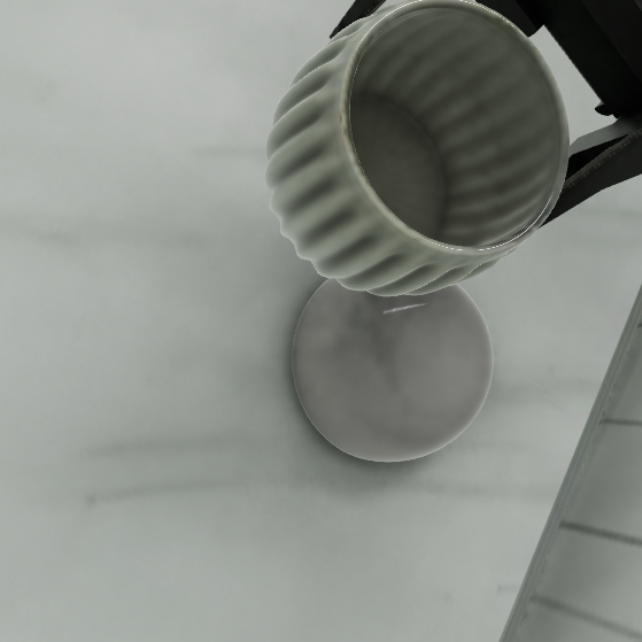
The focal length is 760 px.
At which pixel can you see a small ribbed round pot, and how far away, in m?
[450, 99], 0.299 m

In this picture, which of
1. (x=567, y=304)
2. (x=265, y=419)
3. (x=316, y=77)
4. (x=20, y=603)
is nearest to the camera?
(x=316, y=77)

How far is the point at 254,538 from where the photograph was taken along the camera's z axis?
39.5 centimetres

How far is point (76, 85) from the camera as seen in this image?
37.8 cm

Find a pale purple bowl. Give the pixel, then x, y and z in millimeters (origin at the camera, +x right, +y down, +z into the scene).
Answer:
(423,374), at (51, 27, 379)

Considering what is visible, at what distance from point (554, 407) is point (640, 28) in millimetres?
270

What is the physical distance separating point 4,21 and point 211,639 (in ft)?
1.051

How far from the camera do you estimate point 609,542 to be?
487 mm

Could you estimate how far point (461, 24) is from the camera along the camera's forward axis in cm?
25.3

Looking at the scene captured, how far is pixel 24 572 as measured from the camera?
13.75 inches

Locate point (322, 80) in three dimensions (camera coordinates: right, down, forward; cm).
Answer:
(0.0, -7.4, 23.5)

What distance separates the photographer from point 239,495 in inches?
15.50

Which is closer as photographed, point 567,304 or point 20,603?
point 20,603

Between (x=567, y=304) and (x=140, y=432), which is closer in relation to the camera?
(x=140, y=432)

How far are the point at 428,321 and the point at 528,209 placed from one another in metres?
0.131

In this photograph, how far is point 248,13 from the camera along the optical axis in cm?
41.9

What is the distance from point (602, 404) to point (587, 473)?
51 millimetres

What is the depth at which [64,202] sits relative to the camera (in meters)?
0.371

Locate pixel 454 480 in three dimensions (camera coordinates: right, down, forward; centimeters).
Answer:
(7.9, 9.5, 44.8)
